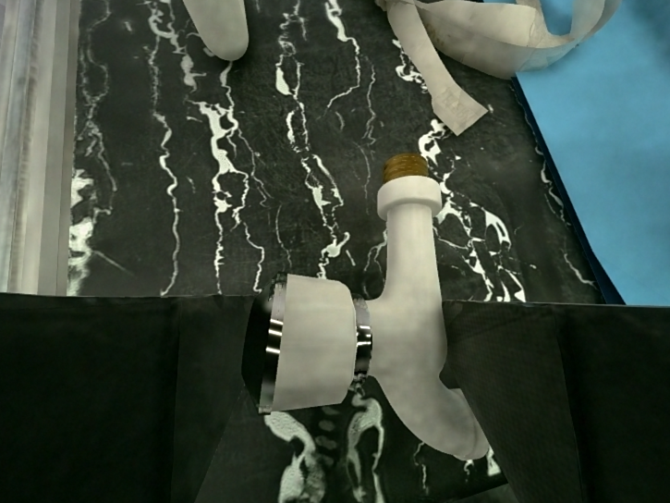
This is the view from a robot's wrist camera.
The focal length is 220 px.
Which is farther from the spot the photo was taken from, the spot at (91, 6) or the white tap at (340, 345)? The spot at (91, 6) is further.
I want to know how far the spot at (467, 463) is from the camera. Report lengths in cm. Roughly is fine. 12 centimeters or so.
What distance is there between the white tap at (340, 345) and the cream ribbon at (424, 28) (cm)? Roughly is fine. ~25 centimeters
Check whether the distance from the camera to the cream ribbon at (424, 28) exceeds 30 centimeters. no
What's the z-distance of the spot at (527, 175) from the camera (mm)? Close to 157 millimeters.
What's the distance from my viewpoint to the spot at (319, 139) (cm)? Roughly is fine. 16 centimeters, roughly.
